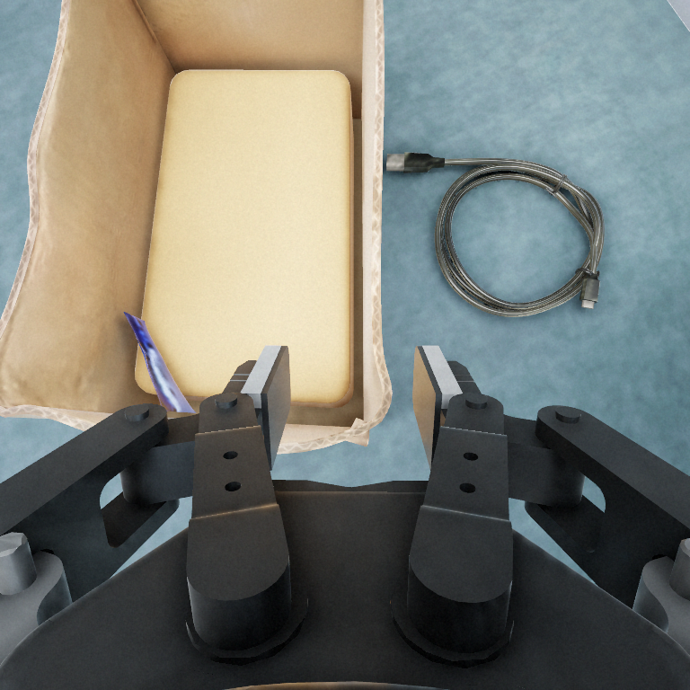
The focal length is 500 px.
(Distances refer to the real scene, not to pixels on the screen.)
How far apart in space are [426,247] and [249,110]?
146mm

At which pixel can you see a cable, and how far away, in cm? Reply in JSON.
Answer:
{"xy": [411, 159], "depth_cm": 35.6}

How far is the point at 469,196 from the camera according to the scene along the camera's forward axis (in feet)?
1.18

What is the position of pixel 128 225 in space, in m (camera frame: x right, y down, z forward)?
(-0.119, -0.066, 0.275)

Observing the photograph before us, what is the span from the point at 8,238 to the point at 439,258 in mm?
317

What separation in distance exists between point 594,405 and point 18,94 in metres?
0.49

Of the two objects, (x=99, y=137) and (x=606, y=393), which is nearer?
(x=99, y=137)

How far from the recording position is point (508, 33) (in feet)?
1.24

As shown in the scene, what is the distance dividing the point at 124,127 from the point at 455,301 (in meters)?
0.23

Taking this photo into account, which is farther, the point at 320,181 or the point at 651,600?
the point at 320,181

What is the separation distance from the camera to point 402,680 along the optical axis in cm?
5.4

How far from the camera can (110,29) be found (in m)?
0.25

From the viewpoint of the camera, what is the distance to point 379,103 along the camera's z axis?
0.20 metres

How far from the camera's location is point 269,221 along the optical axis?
0.29 m

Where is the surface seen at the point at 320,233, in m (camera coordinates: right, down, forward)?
(-0.014, -0.065, 0.289)

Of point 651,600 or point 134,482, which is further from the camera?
point 134,482

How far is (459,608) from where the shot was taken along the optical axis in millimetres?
54

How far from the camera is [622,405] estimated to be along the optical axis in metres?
0.33
